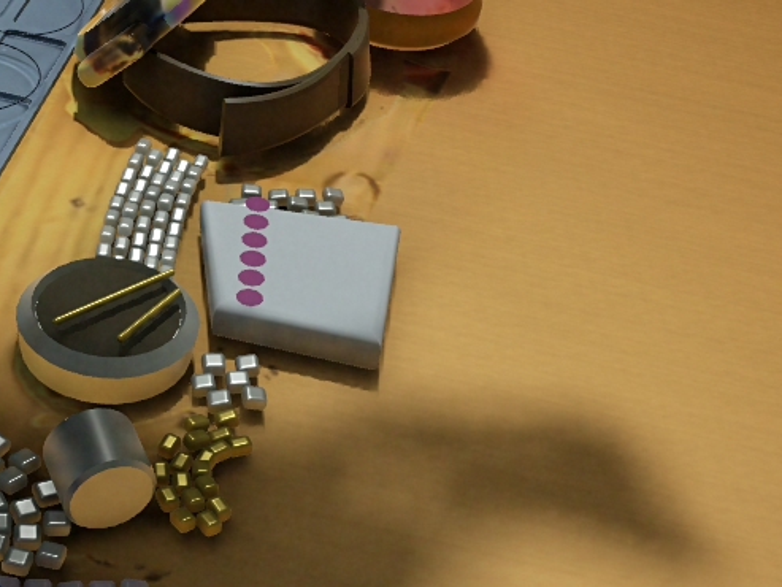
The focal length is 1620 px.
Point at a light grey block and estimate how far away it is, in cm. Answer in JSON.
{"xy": [276, 281], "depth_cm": 35.1}
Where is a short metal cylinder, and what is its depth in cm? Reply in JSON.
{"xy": [81, 451], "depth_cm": 29.5}
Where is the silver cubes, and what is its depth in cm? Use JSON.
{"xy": [208, 384], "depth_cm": 33.3}
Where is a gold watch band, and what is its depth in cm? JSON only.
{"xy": [203, 464], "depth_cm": 31.4}
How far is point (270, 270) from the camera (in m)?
0.35
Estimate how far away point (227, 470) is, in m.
0.32
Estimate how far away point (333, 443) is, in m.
0.33
